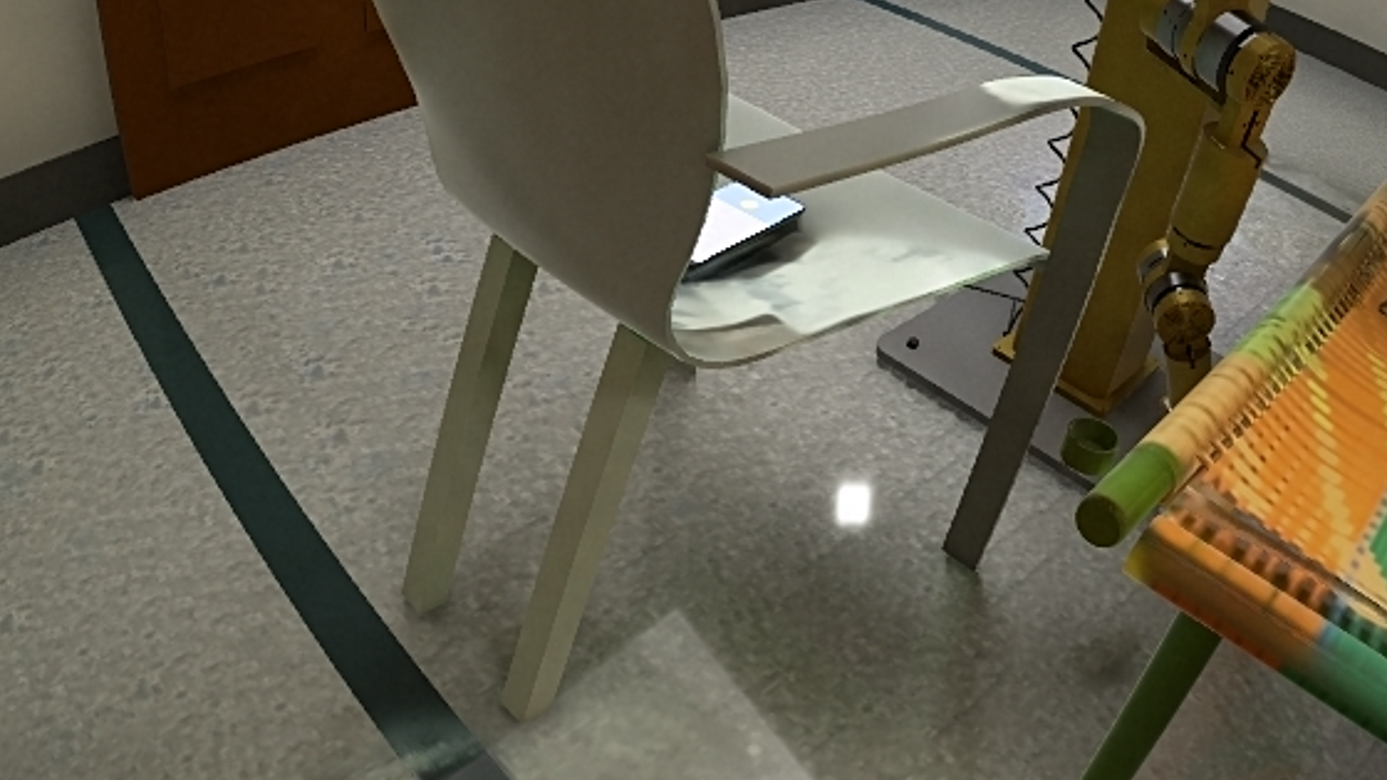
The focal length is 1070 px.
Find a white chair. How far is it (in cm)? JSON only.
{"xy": [513, 6], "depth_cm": 58.3}
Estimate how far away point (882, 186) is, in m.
1.047
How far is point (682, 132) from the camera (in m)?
0.578
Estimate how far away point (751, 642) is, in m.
1.091
